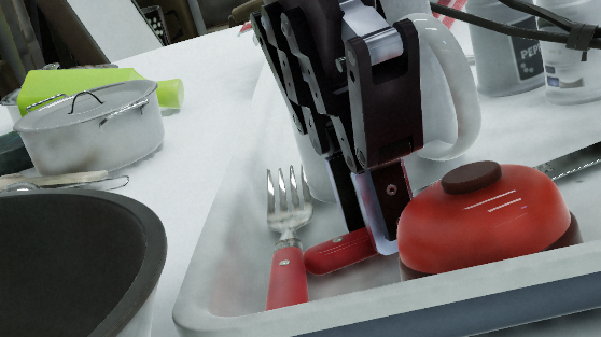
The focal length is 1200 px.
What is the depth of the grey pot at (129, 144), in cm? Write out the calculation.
True size ≈ 8.8 cm
Edges: (31, 160), (161, 118)
Size in the image = √((161 - 31)² + (160 - 118)²) = 137 px
Depth = focal length · true size / size in the image = 1200 · 8.8 / 137 = 77.1 cm
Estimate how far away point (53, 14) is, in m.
1.687
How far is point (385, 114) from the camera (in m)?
0.441
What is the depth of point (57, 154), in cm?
76.0
